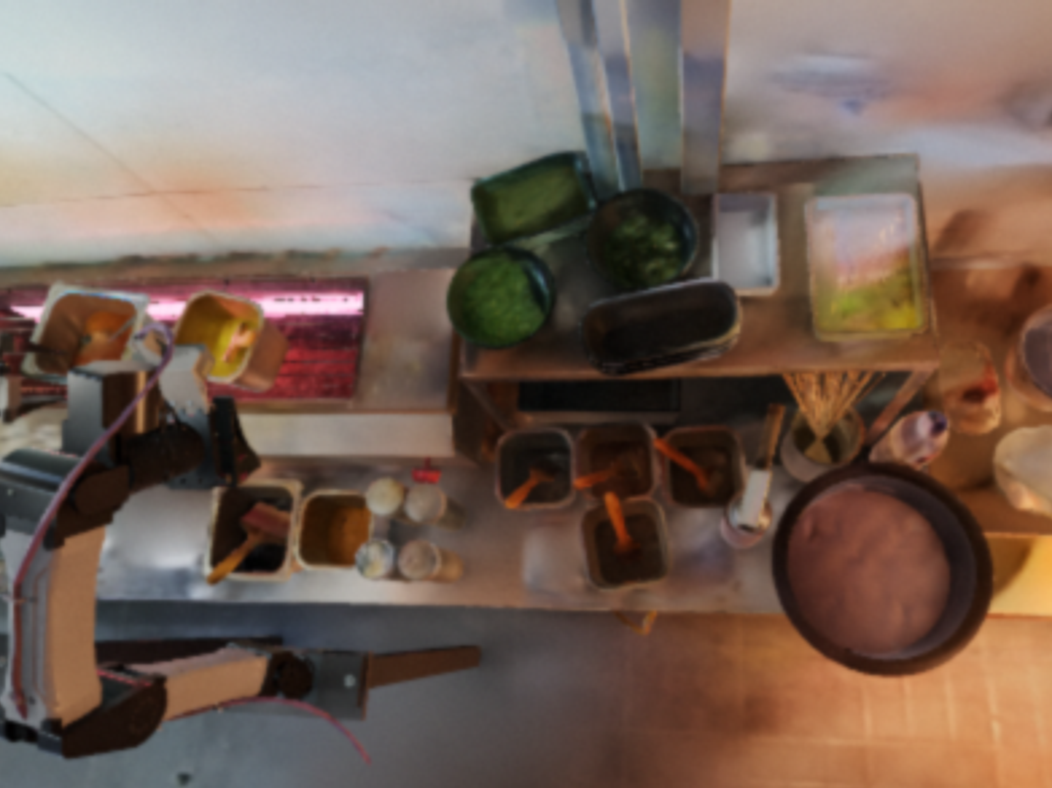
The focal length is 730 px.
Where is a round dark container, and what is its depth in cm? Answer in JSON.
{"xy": [851, 579], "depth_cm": 112.5}
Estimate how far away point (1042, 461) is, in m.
1.14
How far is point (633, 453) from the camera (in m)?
1.26
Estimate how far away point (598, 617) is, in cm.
198.2
